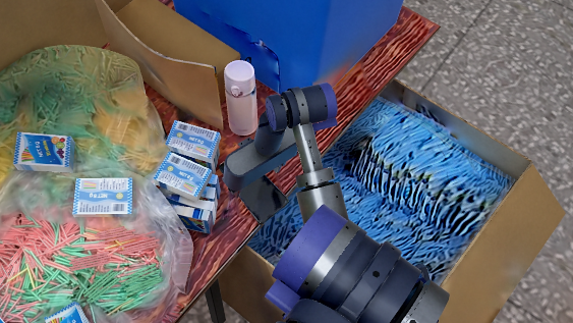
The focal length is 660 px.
Looking through the camera, pixel (93, 317) is about 1.23 m away.
Looking through the camera, the cardboard box at (188, 83) is about 1.34 m away.
Looking through the camera, the pink water bottle at (247, 111) is about 1.39 m away.
Looking through the camera, pixel (240, 109) is about 1.38 m away.
Looking through the camera, pixel (245, 268) is about 1.52 m away.
Looking through the camera, pixel (305, 312) is about 0.63 m away.
